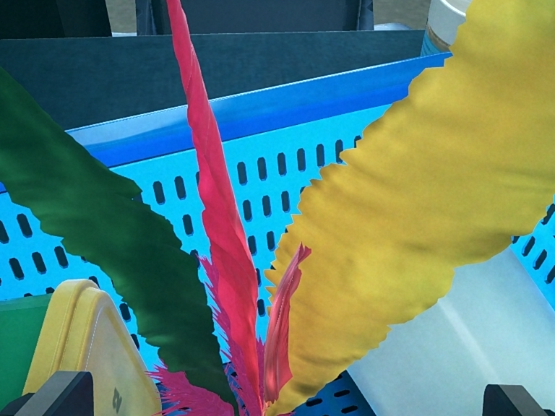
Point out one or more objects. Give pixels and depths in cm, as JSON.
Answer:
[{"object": "colorful feather toy", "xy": [456, 195], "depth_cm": 12.0}]

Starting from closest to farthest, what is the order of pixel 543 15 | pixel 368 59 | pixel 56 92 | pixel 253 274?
pixel 543 15, pixel 253 274, pixel 56 92, pixel 368 59

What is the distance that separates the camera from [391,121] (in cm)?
11.6

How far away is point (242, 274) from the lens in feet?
0.586

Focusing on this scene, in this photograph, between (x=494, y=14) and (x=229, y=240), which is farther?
(x=229, y=240)

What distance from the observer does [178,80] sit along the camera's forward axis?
16.25 inches

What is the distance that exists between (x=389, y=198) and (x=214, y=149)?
1.85 inches

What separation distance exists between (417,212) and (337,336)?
4.7 centimetres

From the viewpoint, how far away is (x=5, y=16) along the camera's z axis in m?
0.576

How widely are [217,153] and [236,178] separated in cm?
7.9

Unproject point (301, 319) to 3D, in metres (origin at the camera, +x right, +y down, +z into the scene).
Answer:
(0.006, 0.028, 0.160)

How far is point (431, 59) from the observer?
9.65 inches

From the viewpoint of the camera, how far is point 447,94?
10.8 centimetres

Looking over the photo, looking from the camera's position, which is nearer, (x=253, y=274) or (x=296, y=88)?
(x=253, y=274)

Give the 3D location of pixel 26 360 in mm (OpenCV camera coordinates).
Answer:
(-67, 40, 171)

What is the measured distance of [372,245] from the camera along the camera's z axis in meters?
0.135

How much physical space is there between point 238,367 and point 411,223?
9.9 centimetres

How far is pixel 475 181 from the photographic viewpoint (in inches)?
4.58
